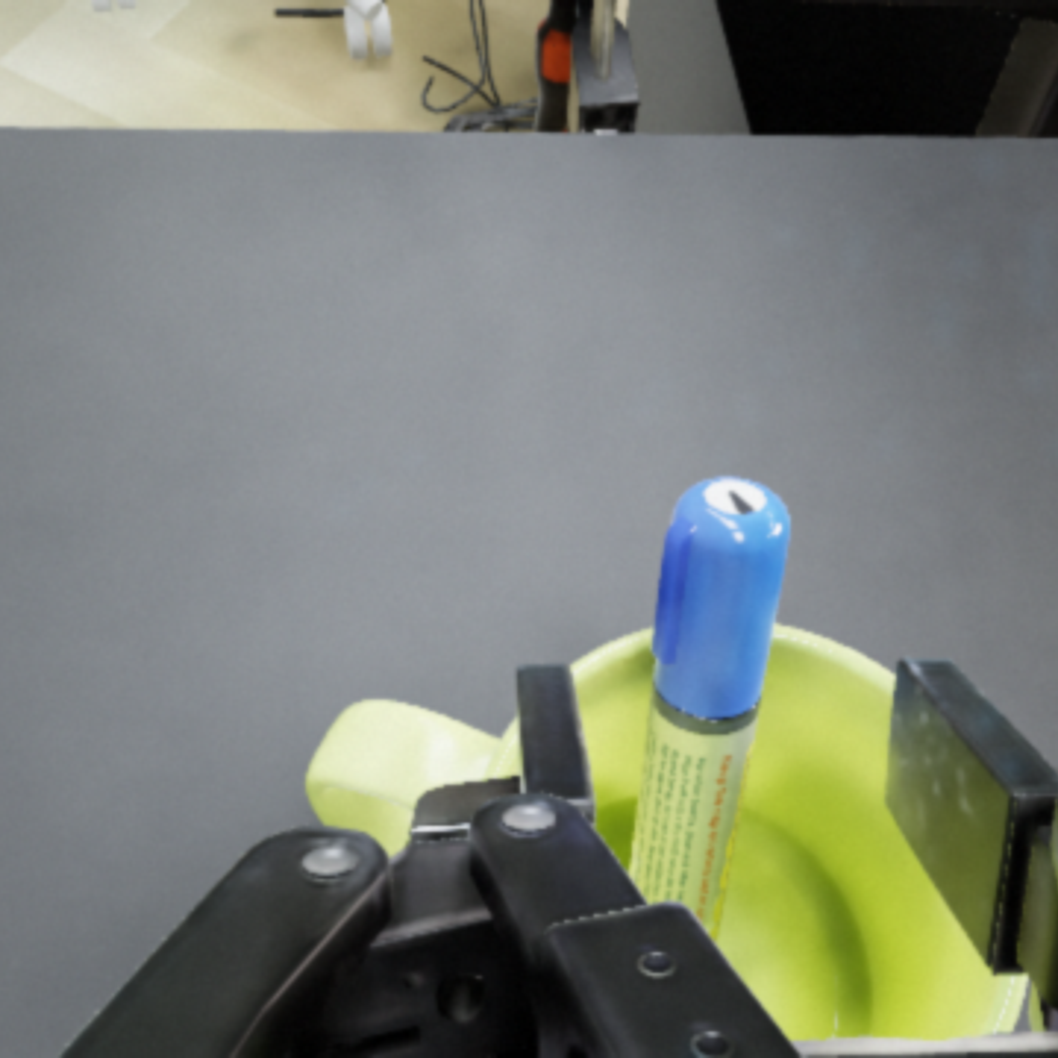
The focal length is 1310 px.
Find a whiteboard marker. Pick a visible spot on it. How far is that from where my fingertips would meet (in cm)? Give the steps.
Where the fingertips would meet: pixel (727, 722), depth ≈ 17.1 cm
Whiteboard marker: pixel (680, 800), depth ≈ 21.8 cm
Forward = object depth - fingertip depth = 21.8 - 17.1 = 4.7 cm
Right of the fingertips ≈ 0.0 cm
Down from the fingertips ≈ 2.0 cm
Straight-line distance = sqrt(forward^2 + right^2 + down^2) = sqrt(4.7^2 + 0.0^2 + 2.0^2) = 5.1 cm
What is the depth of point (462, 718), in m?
0.31
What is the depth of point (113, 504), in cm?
34.1
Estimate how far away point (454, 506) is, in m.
0.34
